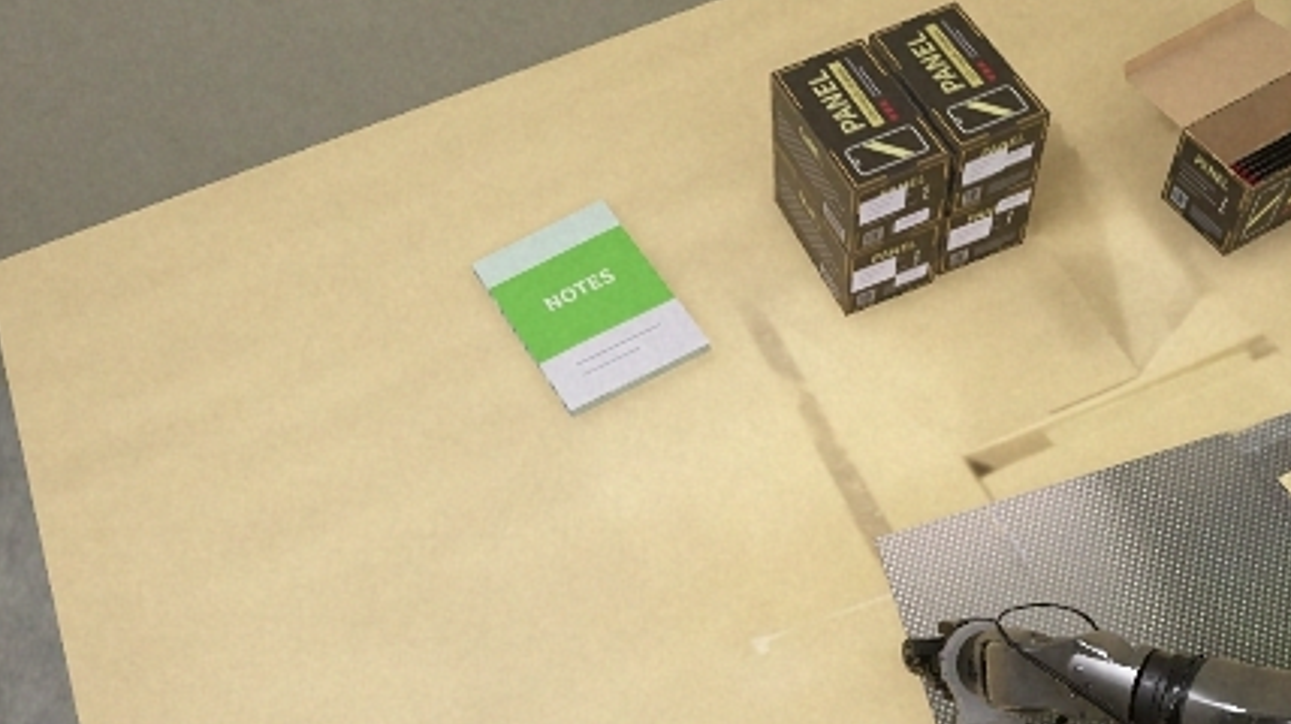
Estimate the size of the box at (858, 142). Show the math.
Actual size: about 18.8 cm
Endpoints: (802, 60), (917, 228)
Apparent size = sqrt((917 - 802)^2 + (228 - 60)^2) = 204 px
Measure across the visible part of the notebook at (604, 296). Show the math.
Actual size: about 15.1 cm
Endpoints: (526, 349), (651, 266)
Apparent size = sqrt((651 - 526)^2 + (349 - 266)^2) = 150 px
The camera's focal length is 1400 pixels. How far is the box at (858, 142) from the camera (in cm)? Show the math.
Distance from the camera = focal length * actual size / apparent size = 1400 * 18.8 / 204 = 129.0 cm
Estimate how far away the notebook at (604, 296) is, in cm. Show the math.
Distance from the camera = focal length * actual size / apparent size = 1400 * 15.1 / 150 = 140.9 cm
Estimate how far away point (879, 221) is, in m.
1.25
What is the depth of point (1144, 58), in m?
1.35
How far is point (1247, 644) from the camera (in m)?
1.14
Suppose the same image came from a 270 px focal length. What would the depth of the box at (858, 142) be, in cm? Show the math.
Distance from the camera = focal length * actual size / apparent size = 270 * 18.8 / 204 = 24.9 cm
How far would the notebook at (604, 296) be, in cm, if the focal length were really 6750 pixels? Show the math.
Distance from the camera = focal length * actual size / apparent size = 6750 * 15.1 / 150 = 679.5 cm
